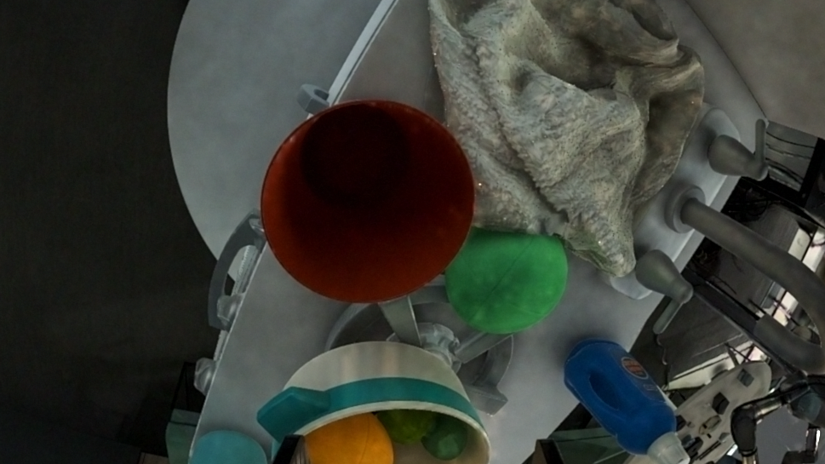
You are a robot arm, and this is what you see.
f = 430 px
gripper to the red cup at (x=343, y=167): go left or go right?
left
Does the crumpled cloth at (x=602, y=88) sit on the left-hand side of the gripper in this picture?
no
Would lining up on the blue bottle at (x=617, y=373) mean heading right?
yes
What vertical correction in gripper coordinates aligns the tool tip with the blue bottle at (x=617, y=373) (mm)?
down 49 mm
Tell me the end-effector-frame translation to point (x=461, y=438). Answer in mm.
right 21 mm, down 63 mm, forward 78 mm
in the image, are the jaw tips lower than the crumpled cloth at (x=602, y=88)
yes
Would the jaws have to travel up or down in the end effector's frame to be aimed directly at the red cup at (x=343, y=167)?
up
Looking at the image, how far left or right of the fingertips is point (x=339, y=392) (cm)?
left 4.1 cm
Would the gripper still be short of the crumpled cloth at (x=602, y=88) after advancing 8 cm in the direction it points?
yes
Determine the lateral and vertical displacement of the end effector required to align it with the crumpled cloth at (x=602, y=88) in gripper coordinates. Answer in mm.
right 101 mm, up 142 mm
